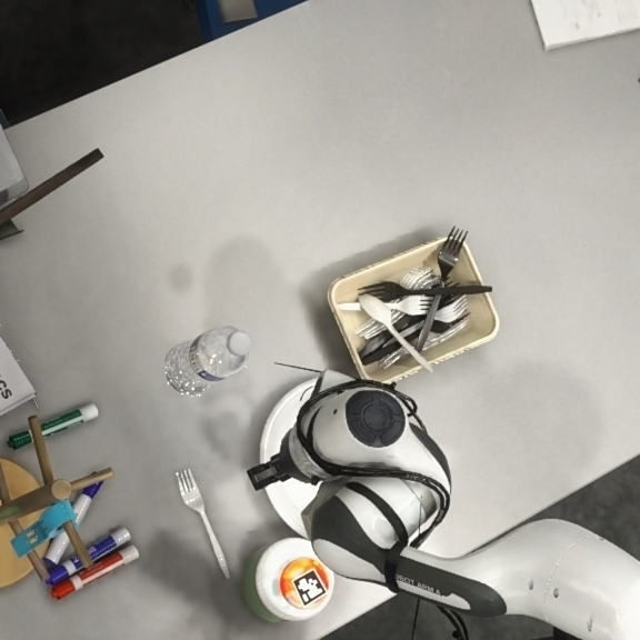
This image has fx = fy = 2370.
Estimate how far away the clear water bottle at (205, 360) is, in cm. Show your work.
Real span ~ 6.4 cm
Edge pixels: (192, 339), (218, 380)
Span in the image = sqrt((218 - 192)**2 + (380 - 339)**2) = 49 px
Depth = focal length * real span / span in the image = 2370 * 6.4 / 49 = 309.6 cm
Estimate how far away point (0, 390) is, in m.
2.898
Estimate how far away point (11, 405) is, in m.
2.901
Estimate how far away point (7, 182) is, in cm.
298.1
